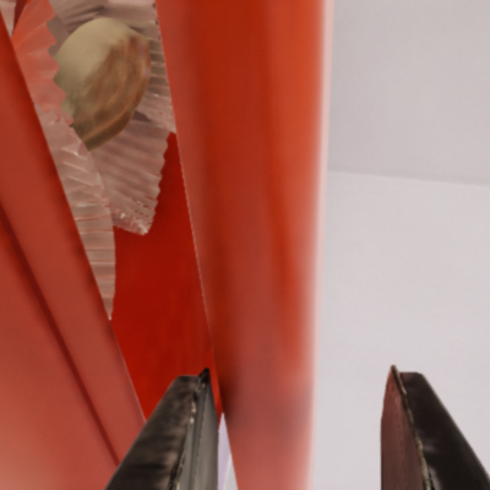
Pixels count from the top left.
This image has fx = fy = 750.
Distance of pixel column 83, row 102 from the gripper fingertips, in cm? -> 11.6
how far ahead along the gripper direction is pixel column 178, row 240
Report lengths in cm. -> 11.3
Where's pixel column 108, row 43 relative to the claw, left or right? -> left
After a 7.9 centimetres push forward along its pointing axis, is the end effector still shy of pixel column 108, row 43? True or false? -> True.
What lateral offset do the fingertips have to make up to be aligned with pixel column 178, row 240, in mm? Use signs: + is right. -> -39
